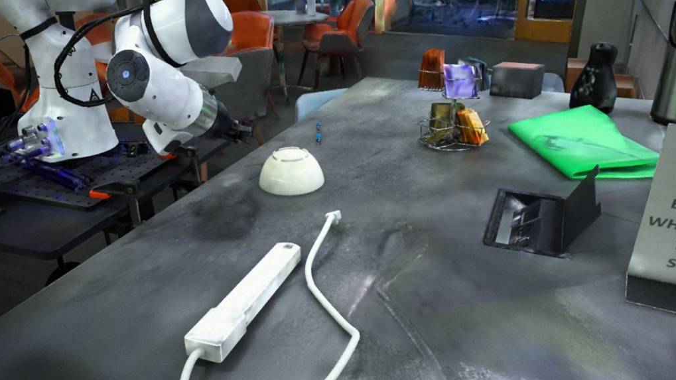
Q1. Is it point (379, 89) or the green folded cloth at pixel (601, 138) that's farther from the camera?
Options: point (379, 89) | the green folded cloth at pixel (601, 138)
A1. point (379, 89)

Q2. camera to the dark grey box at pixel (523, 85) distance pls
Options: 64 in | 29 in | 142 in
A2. 64 in

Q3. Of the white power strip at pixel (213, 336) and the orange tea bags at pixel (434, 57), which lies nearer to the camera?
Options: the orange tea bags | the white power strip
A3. the white power strip

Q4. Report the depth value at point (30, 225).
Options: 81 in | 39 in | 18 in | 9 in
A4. 39 in

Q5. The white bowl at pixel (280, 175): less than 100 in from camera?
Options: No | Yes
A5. Yes

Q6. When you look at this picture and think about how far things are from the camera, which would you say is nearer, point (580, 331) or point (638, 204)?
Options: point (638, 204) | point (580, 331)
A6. point (580, 331)

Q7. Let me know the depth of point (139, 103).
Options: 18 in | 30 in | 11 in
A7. 30 in

